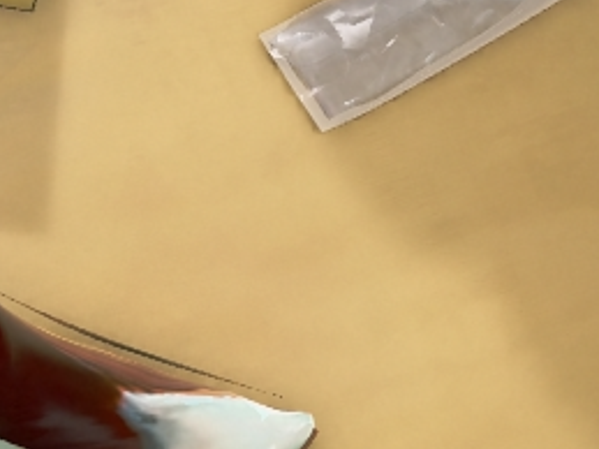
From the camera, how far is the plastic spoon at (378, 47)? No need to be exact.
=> It's roughly 83 cm from the lens.
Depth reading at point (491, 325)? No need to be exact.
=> About 81 cm from the camera.
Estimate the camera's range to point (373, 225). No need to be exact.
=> Approximately 81 cm.
